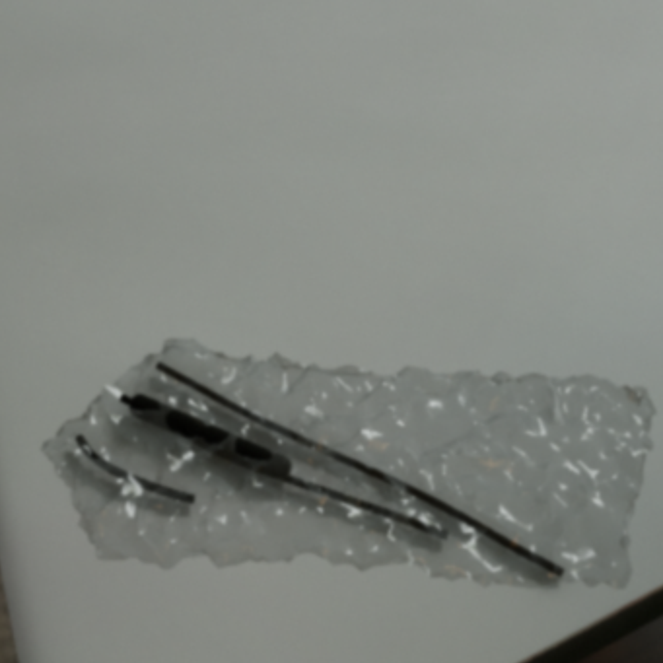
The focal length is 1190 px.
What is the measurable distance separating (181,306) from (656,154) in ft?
0.625

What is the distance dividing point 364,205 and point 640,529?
15.9cm

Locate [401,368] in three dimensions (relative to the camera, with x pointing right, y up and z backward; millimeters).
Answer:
(24, -13, -410)

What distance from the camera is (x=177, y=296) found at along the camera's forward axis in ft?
1.404

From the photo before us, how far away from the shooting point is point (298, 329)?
419 millimetres

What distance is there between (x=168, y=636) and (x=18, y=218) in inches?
6.91

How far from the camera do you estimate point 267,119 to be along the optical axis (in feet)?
1.562

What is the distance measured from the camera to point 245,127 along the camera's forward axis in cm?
47.4

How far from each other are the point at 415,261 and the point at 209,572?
139mm

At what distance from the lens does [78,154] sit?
467 mm

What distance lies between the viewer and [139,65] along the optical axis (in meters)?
0.494

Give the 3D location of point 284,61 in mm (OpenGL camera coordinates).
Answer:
(-19, 108, -494)

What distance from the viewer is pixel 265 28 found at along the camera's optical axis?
0.505 metres

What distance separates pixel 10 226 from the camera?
1.467 ft
